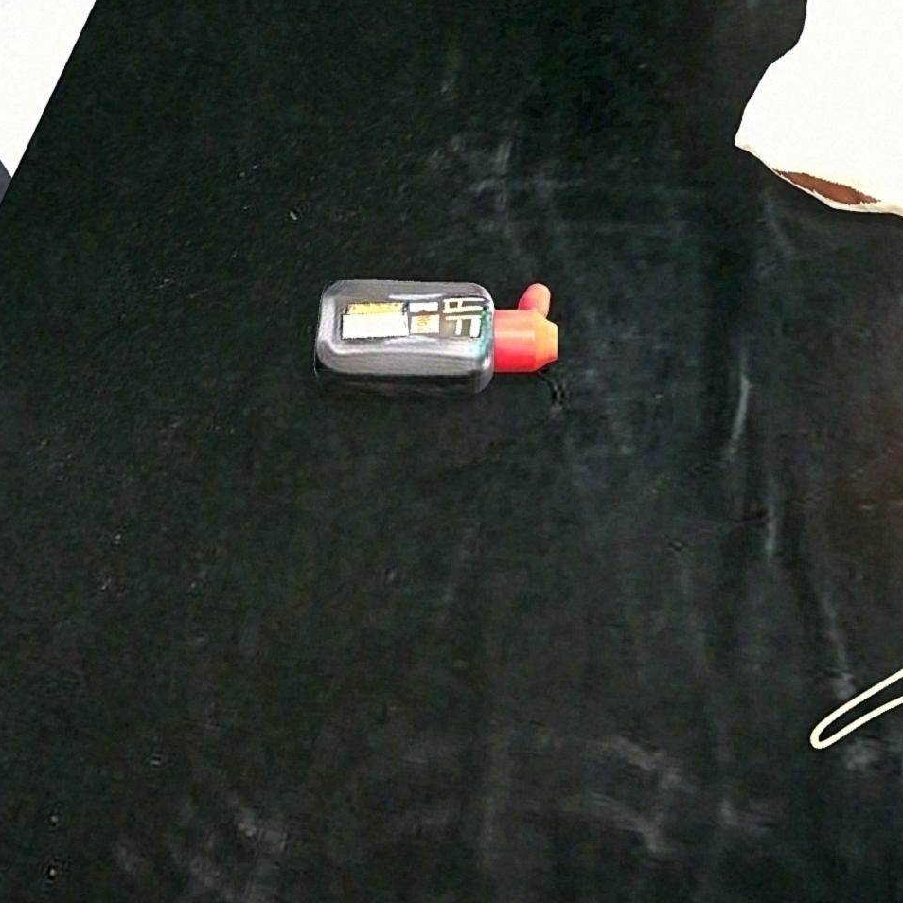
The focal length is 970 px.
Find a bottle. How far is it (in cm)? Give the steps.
Location: (428, 331)
Opposite edges: (316, 336), (494, 339)
Apparent size = √((494 - 316)² + (339 - 336)²) = 178 px
Actual size ≈ 7.8 cm
Distance from the camera = focal length × actual size / apparent size = 970 × 7.8 / 178 = 42.5 cm
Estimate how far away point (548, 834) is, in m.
0.367
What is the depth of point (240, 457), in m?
0.438
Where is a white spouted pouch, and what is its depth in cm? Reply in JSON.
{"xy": [819, 102], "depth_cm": 48.0}
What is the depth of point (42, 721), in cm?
39.0
